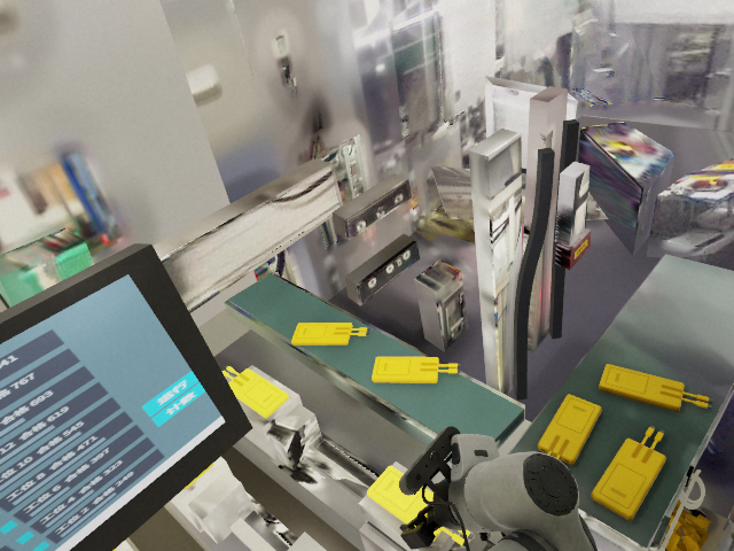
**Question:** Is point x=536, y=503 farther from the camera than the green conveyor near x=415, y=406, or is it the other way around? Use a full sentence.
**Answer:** Between point x=536, y=503 and the green conveyor near x=415, y=406, the more distant from the lens is the green conveyor near x=415, y=406.

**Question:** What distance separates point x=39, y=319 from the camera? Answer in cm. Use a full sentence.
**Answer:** From the viewpoint of this photo, point x=39, y=319 is 63.0 cm away.

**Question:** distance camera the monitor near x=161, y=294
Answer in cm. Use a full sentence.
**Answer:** Along the camera's viewing axis, the monitor near x=161, y=294 is 74.0 cm out.

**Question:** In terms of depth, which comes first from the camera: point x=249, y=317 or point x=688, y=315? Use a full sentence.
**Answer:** Comparing point x=249, y=317 with point x=688, y=315, the nearer to the camera is point x=688, y=315.

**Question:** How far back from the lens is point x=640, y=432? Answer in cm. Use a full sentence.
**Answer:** The camera is separated from point x=640, y=432 by 99.4 cm.

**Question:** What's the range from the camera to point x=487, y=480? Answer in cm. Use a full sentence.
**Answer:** The camera sees point x=487, y=480 at a depth of 67.2 cm.

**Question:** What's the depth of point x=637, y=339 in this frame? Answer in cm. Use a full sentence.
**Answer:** The depth of point x=637, y=339 is 117.8 cm.

